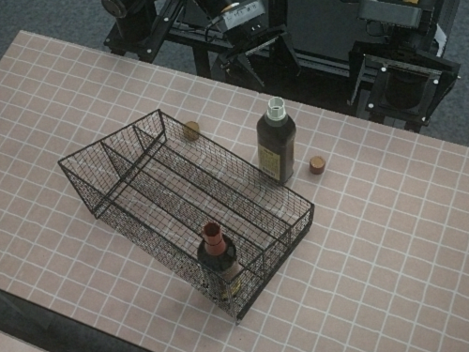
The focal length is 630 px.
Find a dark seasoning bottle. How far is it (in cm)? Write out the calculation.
Pixel: (279, 162)
Endpoints: (257, 140), (295, 140)
Span in the image = 295 - 257 = 38 px
Real span: about 6.7 cm
Distance from the camera = focal length * real span / span in the image = 630 * 6.7 / 38 = 111.1 cm
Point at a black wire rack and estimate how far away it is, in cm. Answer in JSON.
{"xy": [276, 268], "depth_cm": 108.2}
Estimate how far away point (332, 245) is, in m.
1.132
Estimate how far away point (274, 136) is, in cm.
105.0
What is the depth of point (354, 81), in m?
0.876
